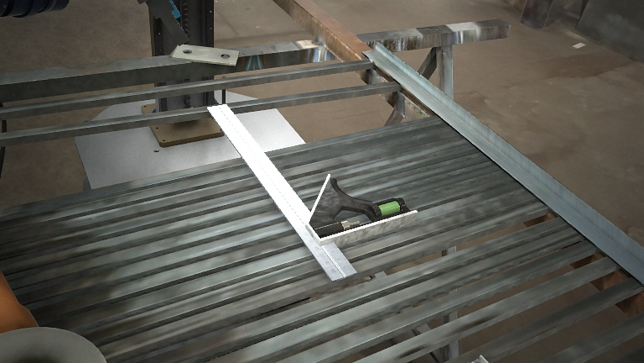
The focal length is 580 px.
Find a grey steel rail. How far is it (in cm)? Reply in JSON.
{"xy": [579, 217], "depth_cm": 60.8}
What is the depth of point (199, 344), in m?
0.43
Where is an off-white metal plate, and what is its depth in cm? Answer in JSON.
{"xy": [216, 58], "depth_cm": 90.2}
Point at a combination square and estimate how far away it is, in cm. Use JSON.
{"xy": [386, 213], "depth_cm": 56.6}
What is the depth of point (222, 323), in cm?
45.6
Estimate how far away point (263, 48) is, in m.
0.96
